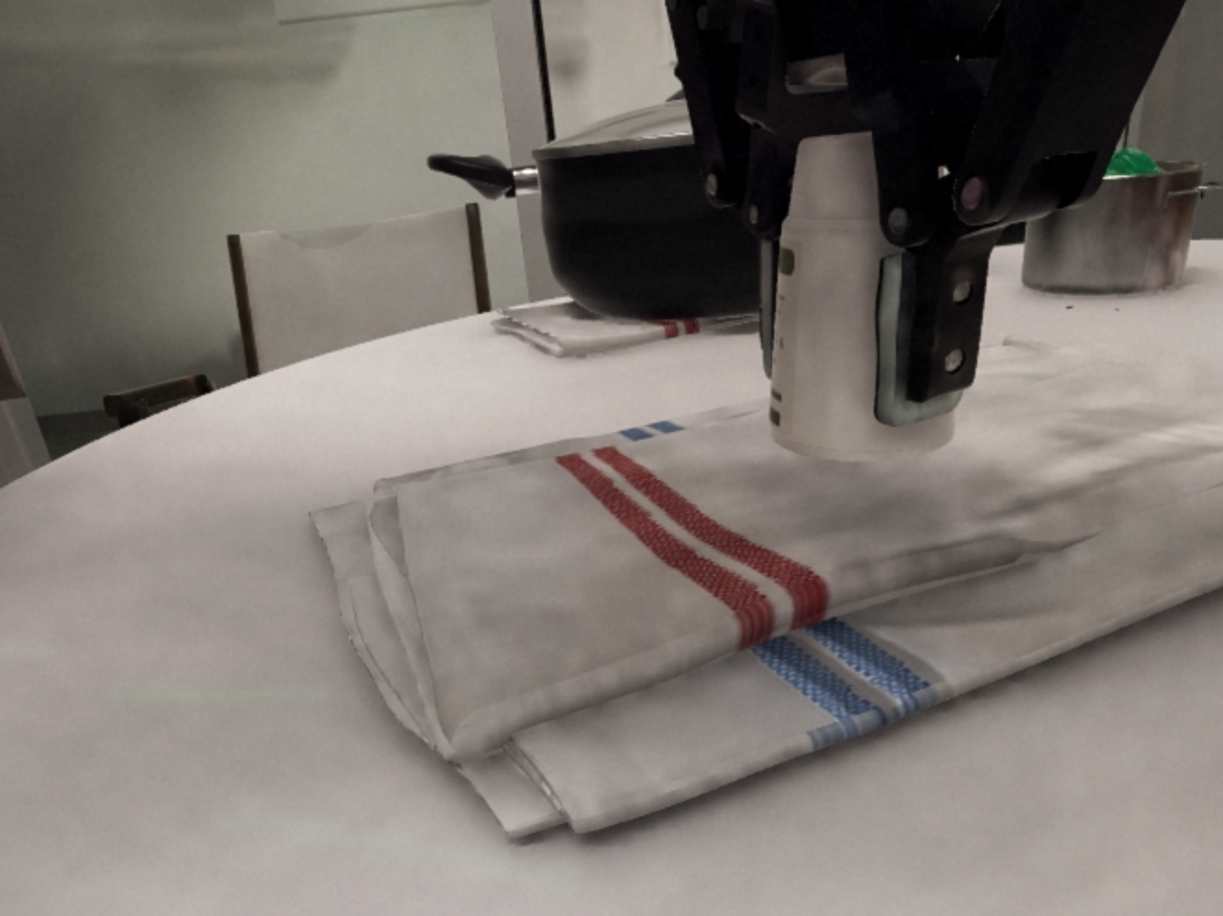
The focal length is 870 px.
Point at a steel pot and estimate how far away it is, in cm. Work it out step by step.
Location: (1153, 209)
Edges: (1130, 175), (1130, 293)
Size in pixels = 293 - 175 = 118 px
Actual size ≈ 6.6 cm
Distance from the camera = focal length · actual size / size in pixels = 870 · 6.6 / 118 = 48.7 cm
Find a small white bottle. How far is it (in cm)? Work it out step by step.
Location: (808, 405)
Edges: (860, 461), (866, 208)
Size in pixels = √((866 - 860)² + (461 - 208)²) = 253 px
Actual size ≈ 5.5 cm
Distance from the camera = focal length · actual size / size in pixels = 870 · 5.5 / 253 = 18.9 cm
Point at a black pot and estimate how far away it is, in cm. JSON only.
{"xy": [665, 257], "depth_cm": 51.5}
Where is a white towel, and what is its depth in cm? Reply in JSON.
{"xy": [850, 673], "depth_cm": 18.6}
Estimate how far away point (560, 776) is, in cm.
16.4
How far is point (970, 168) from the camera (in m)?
0.155
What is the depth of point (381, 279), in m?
1.533
